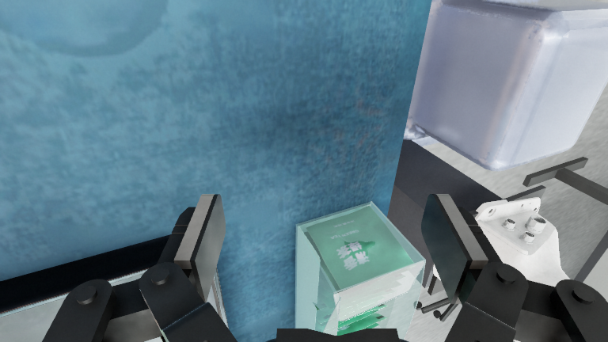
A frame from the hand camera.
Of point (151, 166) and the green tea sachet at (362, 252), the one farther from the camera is the green tea sachet at (362, 252).
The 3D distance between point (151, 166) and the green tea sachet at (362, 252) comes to 199 mm.
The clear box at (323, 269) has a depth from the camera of 301 mm.
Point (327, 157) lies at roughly 325 mm from the camera.
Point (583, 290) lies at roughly 92 mm from the camera.
